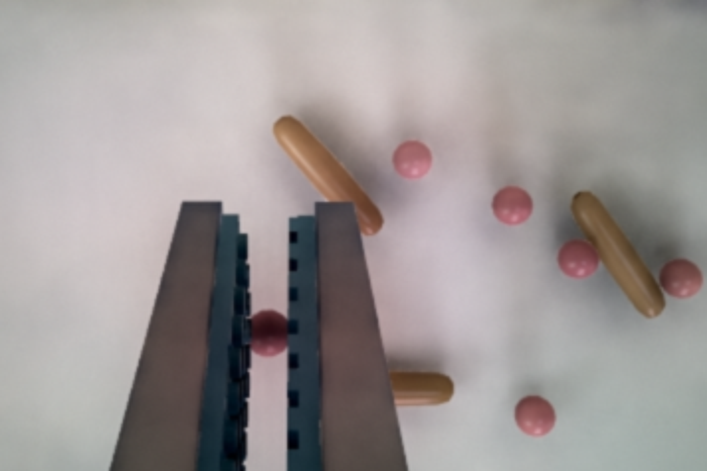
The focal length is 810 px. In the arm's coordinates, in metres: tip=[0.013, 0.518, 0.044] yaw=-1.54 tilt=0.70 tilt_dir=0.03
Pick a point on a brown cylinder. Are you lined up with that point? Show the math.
Brown cylinder: pixel (343, 185)
Where the gripper would land, going straight down: (274, 259)
Gap right in the image ≈ 0.010 m
Gap up in the image ≈ 0.012 m
Image right, in the arm's axes = (cos(yaw), sin(yaw)) = (cos(-1.54), sin(-1.54)) = (0.031, -1.000)
Image up, in the arm's axes = (-sin(yaw), cos(yaw)) = (1.000, 0.031)
Move = gap right · image right + gap up · image up = 0.010 · (0.031, -1.000) + 0.012 · (1.000, 0.031) = (0.012, -0.010) m
Goal = tip + move = (0.013, 0.518) + (0.012, -0.010) = (0.025, 0.508) m
Length of the move = √(0.012² + (-0.010)²) = 0.016 m
Lined up (within 0.02 m)? 0.016 < 0.02, so yes
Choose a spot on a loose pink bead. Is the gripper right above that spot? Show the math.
Loose pink bead: pixel (678, 276)
Where the gripper would land, going straight down: (274, 259)
Gap right in the image ≈ 0.062 m
Gap up in the image ≈ -0.002 m
Image right, in the arm's axes = (cos(yaw), sin(yaw)) = (cos(-1.54), sin(-1.54)) = (0.031, -1.000)
Image up, in the arm's axes = (-sin(yaw), cos(yaw)) = (1.000, 0.031)
Move = gap right · image right + gap up · image up = 0.062 · (0.031, -1.000) + (-0.002) · (1.000, 0.031) = (0.000, -0.062) m
Goal = tip + move = (0.013, 0.518) + (0.000, -0.062) = (0.013, 0.456) m
Length of the move = √(0.000² + (-0.062)²) = 0.062 m
Lined up (within 0.02 m)? 0.062 ≥ 0.02, so no
